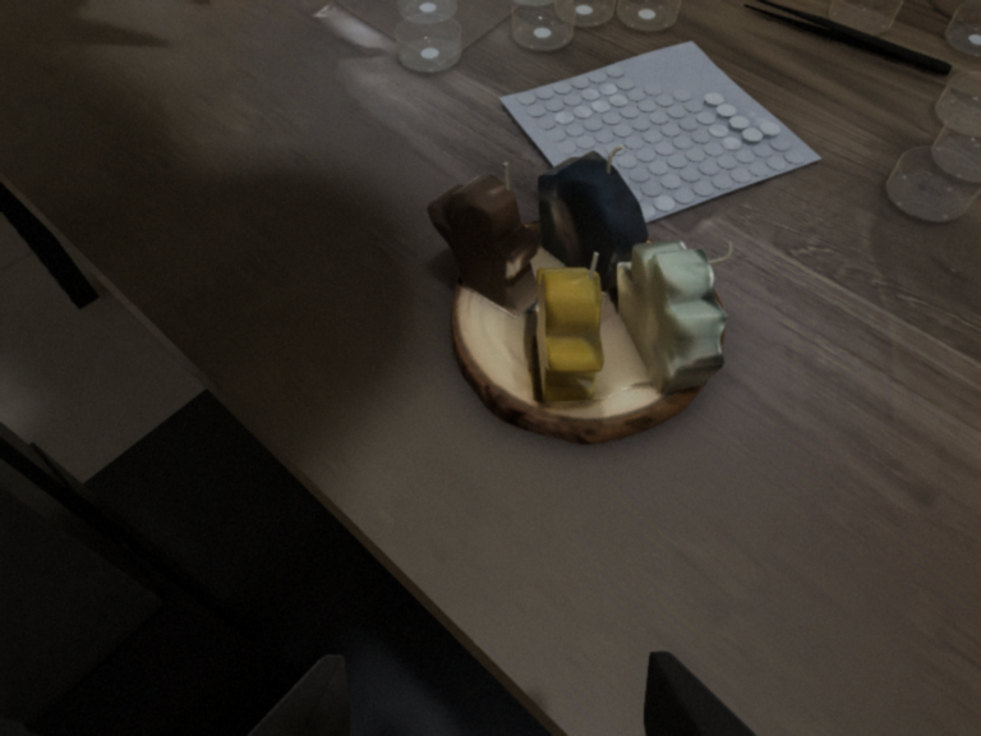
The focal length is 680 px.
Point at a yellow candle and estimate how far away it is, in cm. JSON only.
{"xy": [570, 299], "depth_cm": 22.0}
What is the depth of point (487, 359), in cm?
26.2
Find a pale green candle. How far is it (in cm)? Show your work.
Location: (663, 329)
Edges: (671, 390), (675, 240)
Size in the image = √((675 − 671)² + (390 − 240)²) = 150 px
Real size ≈ 5.4 cm
Distance from the camera = focal length × real size / size in the image = 680 × 5.4 / 150 = 24.5 cm
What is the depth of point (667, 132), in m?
0.351
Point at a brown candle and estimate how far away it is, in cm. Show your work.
Location: (501, 248)
Edges: (466, 185), (521, 311)
Size in the image = √((521 − 466)² + (311 − 185)²) = 137 px
Real size ≈ 5.5 cm
Distance from the camera = focal length × real size / size in the image = 680 × 5.5 / 137 = 27.3 cm
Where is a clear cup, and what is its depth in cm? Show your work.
Location: (422, 32)
Edges: (395, 42), (461, 42)
Size in the image = 461 − 395 = 66 px
Real size ≈ 3.6 cm
Distance from the camera = focal length × real size / size in the image = 680 × 3.6 / 66 = 37.1 cm
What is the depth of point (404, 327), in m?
0.285
